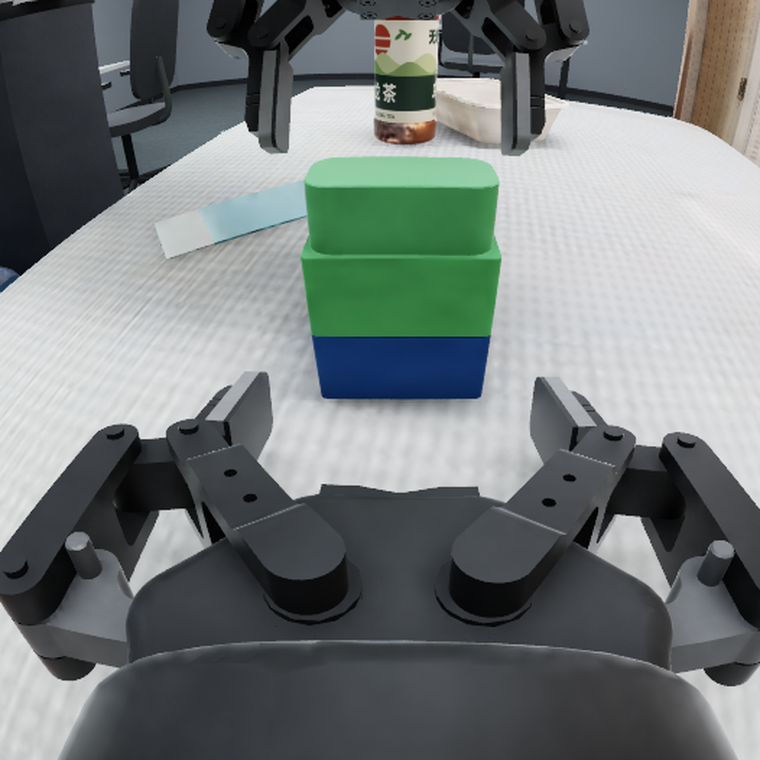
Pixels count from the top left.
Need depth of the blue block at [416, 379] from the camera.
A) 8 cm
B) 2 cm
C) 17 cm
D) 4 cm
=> C
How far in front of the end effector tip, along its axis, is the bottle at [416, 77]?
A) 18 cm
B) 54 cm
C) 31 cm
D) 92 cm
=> C
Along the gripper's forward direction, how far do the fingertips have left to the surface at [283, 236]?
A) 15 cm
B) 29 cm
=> A
